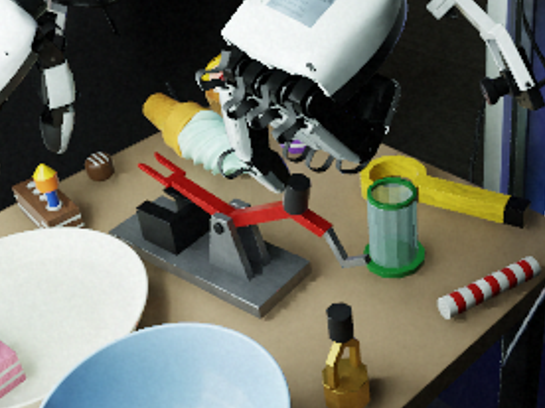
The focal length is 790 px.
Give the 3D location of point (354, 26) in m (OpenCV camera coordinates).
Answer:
(0.043, -0.093, 0.409)

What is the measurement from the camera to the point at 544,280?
24.18 inches

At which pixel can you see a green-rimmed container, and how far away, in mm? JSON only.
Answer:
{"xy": [395, 249], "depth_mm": 622}

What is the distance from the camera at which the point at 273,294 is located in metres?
0.615

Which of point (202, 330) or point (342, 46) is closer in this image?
point (342, 46)

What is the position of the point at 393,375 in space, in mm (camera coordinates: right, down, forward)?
(85, 120, 555)

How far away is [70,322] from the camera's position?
0.630m

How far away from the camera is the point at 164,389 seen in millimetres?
529

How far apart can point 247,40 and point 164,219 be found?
0.822 feet

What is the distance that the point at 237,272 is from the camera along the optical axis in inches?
24.97

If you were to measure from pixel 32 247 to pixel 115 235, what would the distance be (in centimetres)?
7.0

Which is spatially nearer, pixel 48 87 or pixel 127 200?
pixel 48 87

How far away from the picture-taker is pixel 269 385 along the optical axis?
19.29 inches

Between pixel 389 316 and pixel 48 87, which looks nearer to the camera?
pixel 389 316

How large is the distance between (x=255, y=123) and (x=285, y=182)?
0.082 metres

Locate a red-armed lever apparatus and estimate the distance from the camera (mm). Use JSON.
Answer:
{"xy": [182, 249], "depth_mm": 670}

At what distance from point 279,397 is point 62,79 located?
14.50 inches

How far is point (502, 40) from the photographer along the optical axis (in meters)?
0.433

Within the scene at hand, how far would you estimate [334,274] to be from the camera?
0.646 meters
